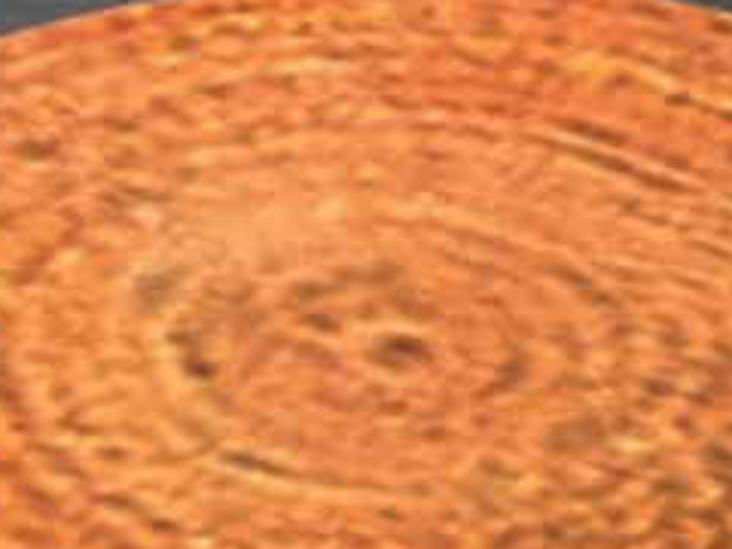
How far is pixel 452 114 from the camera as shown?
75.7 centimetres

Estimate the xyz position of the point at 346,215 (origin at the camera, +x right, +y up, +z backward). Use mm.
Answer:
(-2, 6, -739)

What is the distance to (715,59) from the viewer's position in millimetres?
768

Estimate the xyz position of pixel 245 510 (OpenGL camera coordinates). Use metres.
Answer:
(-0.012, -0.023, -0.690)

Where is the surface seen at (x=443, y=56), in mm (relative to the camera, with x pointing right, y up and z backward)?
(8, 23, -768)

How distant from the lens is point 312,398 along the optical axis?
0.708 m

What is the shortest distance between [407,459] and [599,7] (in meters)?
0.095

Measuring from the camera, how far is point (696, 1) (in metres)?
0.789

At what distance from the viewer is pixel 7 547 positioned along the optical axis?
0.684m

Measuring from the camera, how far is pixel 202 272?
0.728m

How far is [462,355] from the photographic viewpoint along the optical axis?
2.347 feet

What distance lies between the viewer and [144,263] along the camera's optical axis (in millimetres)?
729

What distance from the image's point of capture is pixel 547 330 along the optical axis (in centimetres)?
71.9
